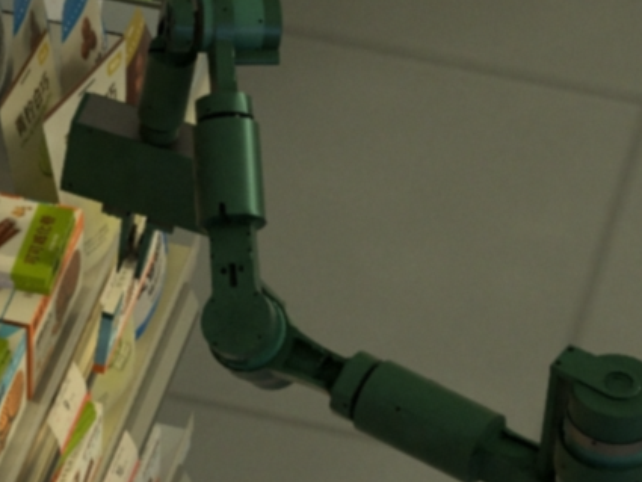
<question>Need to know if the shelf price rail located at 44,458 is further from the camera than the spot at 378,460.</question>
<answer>no</answer>
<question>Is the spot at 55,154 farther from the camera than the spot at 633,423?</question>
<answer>yes</answer>
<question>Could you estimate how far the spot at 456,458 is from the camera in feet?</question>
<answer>12.1 ft</answer>
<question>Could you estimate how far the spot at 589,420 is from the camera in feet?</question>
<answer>11.7 ft</answer>
